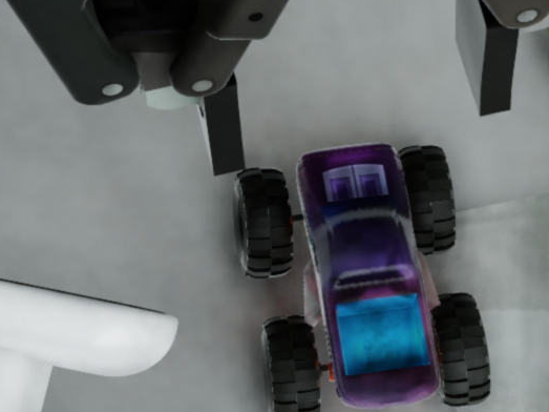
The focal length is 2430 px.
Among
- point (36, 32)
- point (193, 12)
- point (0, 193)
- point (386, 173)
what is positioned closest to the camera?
point (36, 32)

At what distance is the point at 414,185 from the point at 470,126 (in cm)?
4.4

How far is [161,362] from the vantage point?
1.952 ft

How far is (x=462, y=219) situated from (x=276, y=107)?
5.7 centimetres

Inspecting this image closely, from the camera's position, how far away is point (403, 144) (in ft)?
2.039

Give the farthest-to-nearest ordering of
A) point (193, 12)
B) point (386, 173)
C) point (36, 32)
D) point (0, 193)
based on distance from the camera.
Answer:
point (0, 193), point (386, 173), point (193, 12), point (36, 32)

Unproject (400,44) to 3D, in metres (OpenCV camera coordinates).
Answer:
(0.033, -0.042, 0.635)

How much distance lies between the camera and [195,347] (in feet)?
1.958

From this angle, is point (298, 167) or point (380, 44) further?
point (380, 44)

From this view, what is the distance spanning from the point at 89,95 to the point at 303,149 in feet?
0.474

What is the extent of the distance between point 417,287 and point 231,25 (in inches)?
4.38

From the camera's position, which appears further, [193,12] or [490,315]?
[490,315]

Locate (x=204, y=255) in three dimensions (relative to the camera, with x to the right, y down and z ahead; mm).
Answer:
(-18, 12, 608)

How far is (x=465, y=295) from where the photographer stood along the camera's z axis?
57.6cm

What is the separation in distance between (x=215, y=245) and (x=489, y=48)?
0.405 feet

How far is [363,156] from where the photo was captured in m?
0.576

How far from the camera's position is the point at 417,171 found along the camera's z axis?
0.587m

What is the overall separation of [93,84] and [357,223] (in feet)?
0.325

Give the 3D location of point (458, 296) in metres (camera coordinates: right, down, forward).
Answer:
(0.044, 0.022, 0.576)

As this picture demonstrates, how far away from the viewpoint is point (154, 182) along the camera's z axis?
617mm

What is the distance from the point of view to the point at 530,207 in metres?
0.611

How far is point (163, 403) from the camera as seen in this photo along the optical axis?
0.590 meters

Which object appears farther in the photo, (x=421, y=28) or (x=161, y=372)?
(x=421, y=28)
